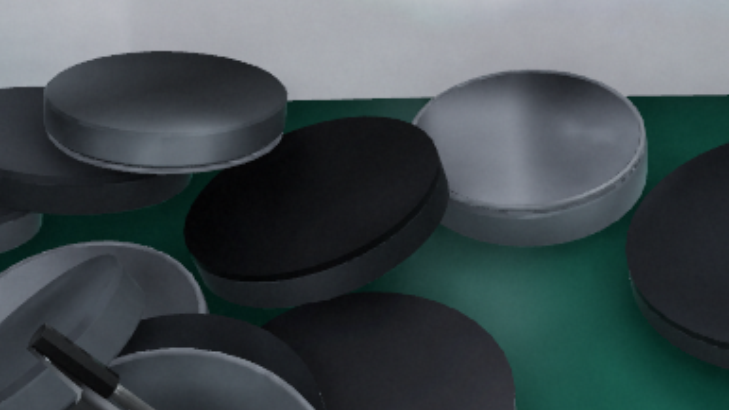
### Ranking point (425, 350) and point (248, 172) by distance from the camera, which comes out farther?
Point (248, 172)

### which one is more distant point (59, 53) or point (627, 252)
Point (59, 53)

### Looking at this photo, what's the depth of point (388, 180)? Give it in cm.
About 21.5 cm

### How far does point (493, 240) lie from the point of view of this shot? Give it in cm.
About 22.3 cm

